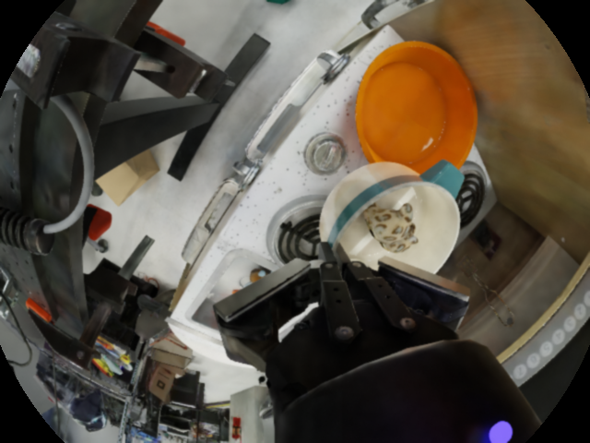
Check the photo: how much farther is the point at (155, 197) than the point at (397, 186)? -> 706 mm.
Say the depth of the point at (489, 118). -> 169 mm.
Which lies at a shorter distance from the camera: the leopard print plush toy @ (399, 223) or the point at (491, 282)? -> The leopard print plush toy @ (399, 223).
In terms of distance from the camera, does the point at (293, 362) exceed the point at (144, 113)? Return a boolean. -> False
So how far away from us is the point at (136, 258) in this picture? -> 262 mm.
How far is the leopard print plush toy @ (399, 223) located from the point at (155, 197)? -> 975 mm.
